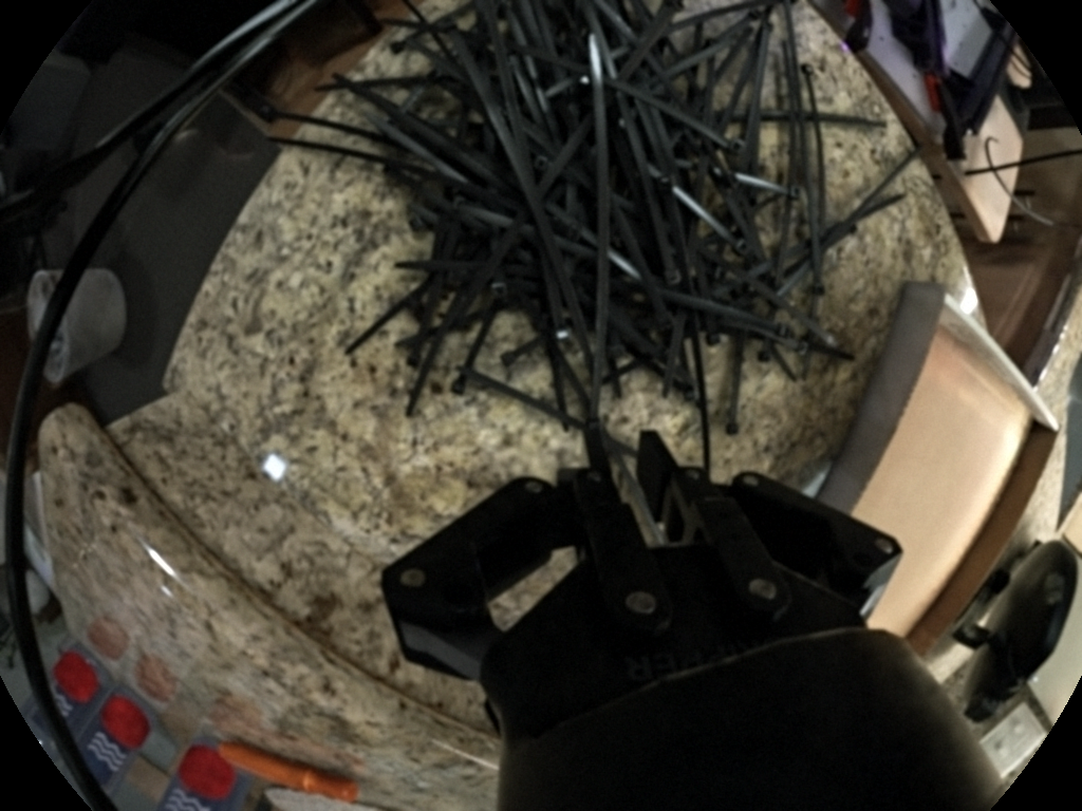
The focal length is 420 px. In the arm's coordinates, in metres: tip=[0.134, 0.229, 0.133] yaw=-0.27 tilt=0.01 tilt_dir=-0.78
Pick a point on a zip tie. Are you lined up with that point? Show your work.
Zip tie: pixel (594, 53)
Spot straight below the gripper: (601, 409)
Error right in the image ~ -0.010 m
Error up in the image ~ 0.172 m
Image right, in the arm's axes = (cos(yaw), sin(yaw)) = (cos(-0.27), sin(-0.27)) = (0.964, -0.267)
Image up, in the arm's axes = (-sin(yaw), cos(yaw)) = (0.267, 0.964)
Move = error right * image right + error up * image up = -0.010 * (0.964, -0.267) + 0.172 * (0.267, 0.964) = (0.036, 0.168) m
New position = tip + move = (0.134, 0.229) + (0.036, 0.168) = (0.170, 0.397) m
Distance to move = sqrt(0.036**2 + 0.168**2) = 0.172 m
Lined up (within 0.02 m)? 0.172 >= 0.02, so no
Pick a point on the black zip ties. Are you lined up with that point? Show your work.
Black zip ties: pixel (700, 299)
Spot straight below the gripper: (601, 409)
Error right in the image ~ 0.040 m
Error up in the image ~ 0.063 m
Image right, in the arm's axes = (cos(yaw), sin(yaw)) = (cos(-0.27), sin(-0.27)) = (0.964, -0.267)
Image up, in the arm's axes = (-sin(yaw), cos(yaw)) = (0.267, 0.964)
Move = error right * image right + error up * image up = 0.040 * (0.964, -0.267) + 0.063 * (0.267, 0.964) = (0.055, 0.050) m
New position = tip + move = (0.134, 0.229) + (0.055, 0.050) = (0.189, 0.279) m
Distance to move = sqrt(0.055**2 + 0.050**2) = 0.074 m
Lined up (within 0.02 m)? 0.074 >= 0.02, so no
